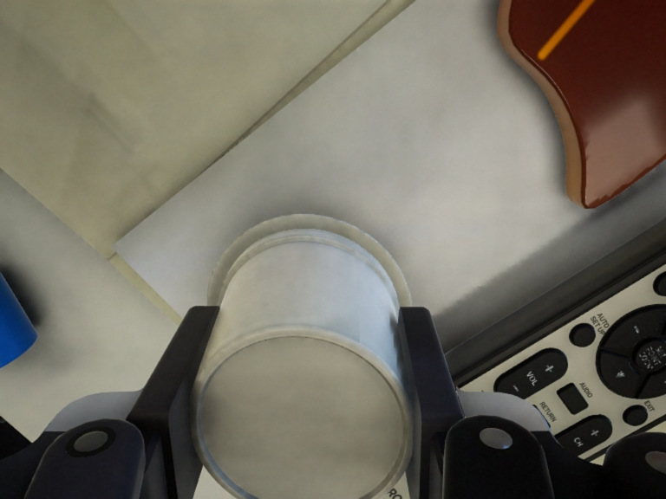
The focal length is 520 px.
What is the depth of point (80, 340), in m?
0.211
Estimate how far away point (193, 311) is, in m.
0.102
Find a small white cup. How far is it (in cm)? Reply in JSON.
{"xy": [267, 366], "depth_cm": 8.2}
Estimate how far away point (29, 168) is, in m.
0.147
